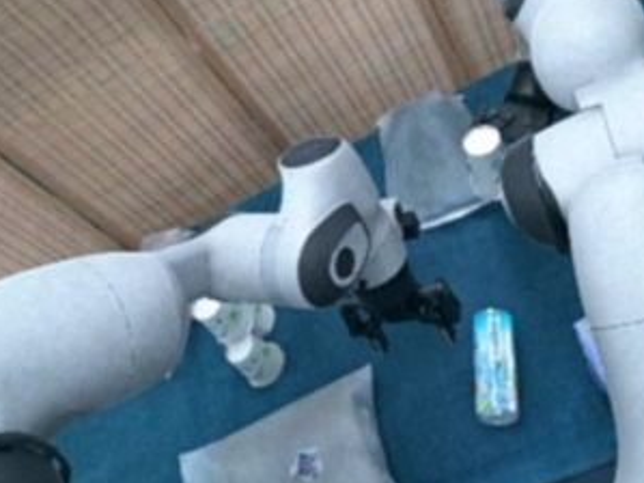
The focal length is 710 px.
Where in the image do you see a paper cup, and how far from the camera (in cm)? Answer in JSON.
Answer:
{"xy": [250, 363], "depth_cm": 112.6}

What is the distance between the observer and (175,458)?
118.4 centimetres

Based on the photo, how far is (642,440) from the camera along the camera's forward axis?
1.553ft

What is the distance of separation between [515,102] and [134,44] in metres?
0.853

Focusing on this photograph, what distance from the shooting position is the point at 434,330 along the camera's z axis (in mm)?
1078

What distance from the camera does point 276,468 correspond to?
1033 mm

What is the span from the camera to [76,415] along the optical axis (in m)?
0.483

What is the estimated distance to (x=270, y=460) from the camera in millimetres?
1046

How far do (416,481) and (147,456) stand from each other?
47.5 centimetres

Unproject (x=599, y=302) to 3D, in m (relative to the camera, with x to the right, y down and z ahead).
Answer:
(0.196, 0.043, 0.489)

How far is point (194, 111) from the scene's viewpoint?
162.4 centimetres

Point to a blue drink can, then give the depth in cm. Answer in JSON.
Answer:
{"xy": [494, 410], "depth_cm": 92.3}

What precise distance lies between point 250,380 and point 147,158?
2.400ft

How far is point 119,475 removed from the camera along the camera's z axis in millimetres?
1218

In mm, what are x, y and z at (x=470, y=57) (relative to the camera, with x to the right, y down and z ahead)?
(359, -444, 1650)
